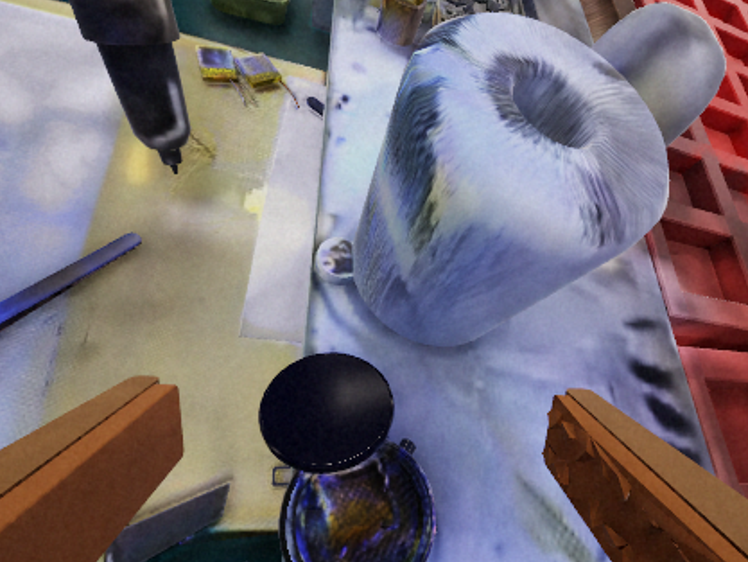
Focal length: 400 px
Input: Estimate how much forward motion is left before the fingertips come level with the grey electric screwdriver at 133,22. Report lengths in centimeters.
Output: 12.4 centimeters
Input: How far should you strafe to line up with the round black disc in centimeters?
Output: Left: 2.2 centimeters
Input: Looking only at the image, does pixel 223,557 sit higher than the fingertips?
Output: No
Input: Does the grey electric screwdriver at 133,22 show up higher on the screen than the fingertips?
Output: Yes
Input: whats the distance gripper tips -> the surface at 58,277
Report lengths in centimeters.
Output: 21.2 centimeters
